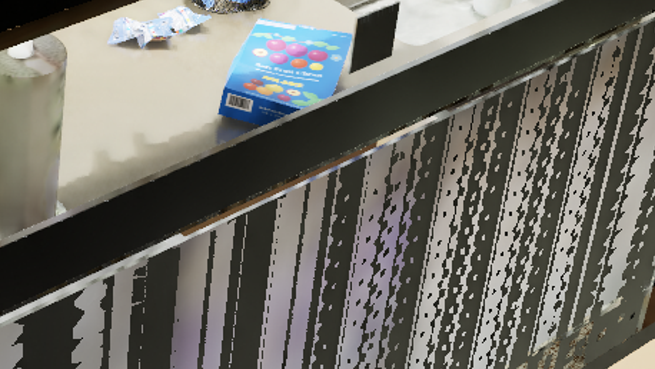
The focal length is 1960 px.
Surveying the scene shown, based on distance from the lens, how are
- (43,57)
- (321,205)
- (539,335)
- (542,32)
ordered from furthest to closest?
(539,335) → (542,32) → (321,205) → (43,57)

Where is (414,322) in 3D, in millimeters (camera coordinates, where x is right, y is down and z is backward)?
(161, 257, -3649)

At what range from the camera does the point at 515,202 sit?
145.85 inches

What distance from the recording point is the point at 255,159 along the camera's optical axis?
301.2 centimetres

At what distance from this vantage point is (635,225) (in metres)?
4.115

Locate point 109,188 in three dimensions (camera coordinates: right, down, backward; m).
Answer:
(-0.334, 0.006, -3.014)

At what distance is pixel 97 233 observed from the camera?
282.4 centimetres

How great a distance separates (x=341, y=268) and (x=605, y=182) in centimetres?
80.3

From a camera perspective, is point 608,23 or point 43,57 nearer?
point 43,57

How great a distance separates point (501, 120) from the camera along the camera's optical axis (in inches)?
137.83

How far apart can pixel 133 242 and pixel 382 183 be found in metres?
0.587

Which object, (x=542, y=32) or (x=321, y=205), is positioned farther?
(x=542, y=32)

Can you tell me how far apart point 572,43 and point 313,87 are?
22.69 inches

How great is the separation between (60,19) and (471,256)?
130.7 cm

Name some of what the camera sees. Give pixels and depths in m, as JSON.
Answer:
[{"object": "sachet", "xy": [165, 26], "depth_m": 3.372}]

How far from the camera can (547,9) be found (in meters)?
3.419

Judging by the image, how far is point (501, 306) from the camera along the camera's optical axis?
12.704 ft

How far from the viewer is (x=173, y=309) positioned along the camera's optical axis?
3059 mm
